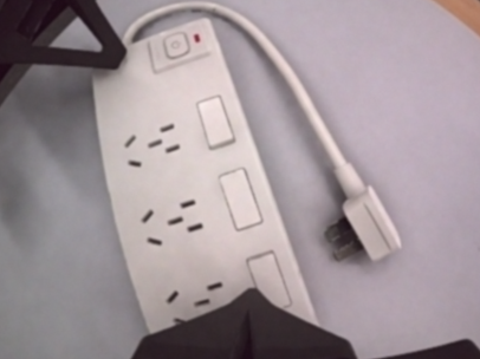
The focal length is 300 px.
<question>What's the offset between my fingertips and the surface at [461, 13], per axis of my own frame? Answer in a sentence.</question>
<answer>Seen from the gripper's frame, the fingertips reach the surface at [461, 13] by moving 8.5 in to the right, 8.1 in up and 5.6 in forward.</answer>
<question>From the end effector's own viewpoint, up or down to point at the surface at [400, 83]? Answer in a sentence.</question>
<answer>To aim directly at the surface at [400, 83], the end effector must shift, in its own camera frame, up.</answer>
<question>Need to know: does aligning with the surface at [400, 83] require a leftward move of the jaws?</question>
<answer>No.</answer>
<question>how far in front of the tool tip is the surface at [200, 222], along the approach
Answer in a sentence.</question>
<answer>Moving straight along its axis, the tool tip reaches the level of the surface at [200, 222] after 1.1 in.</answer>
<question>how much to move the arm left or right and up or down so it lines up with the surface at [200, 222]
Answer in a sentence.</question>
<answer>To line the gripper up with the surface at [200, 222], it should move 1.0 in to the left and 1.1 in up.</answer>
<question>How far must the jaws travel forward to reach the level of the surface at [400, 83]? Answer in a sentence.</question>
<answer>The along-axis distance from the fingertips to the surface at [400, 83] works out to 3.3 in.</answer>
